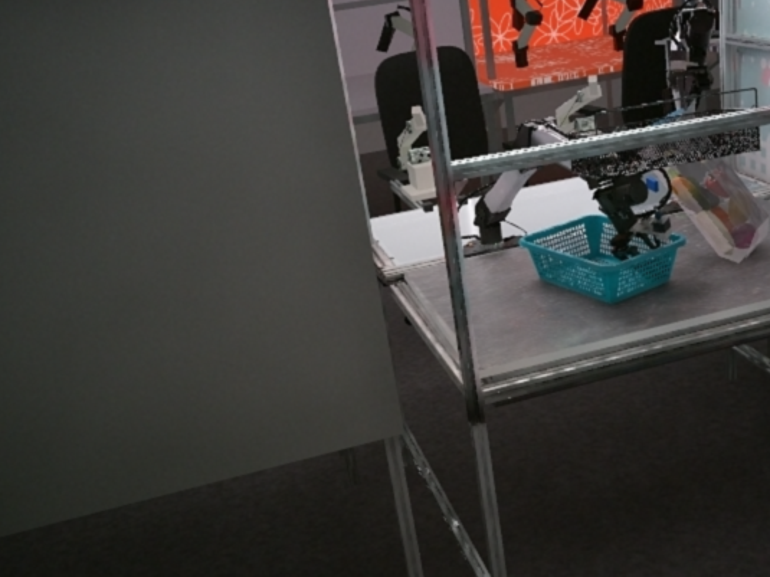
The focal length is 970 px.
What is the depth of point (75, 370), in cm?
168.7
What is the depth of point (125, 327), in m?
1.686
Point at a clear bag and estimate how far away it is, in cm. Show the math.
Position in the image: (737, 222)
Edges: (692, 221), (742, 182)
Size in pixels = sqrt((742 - 692)^2 + (221 - 182)^2) = 63 px
True size ≈ 15.9 cm
Depth = focal length * true size / size in pixels = 970 * 15.9 / 63 = 244.8 cm
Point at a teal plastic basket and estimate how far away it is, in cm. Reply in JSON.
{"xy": [605, 275], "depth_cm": 218.9}
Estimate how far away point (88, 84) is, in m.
1.527
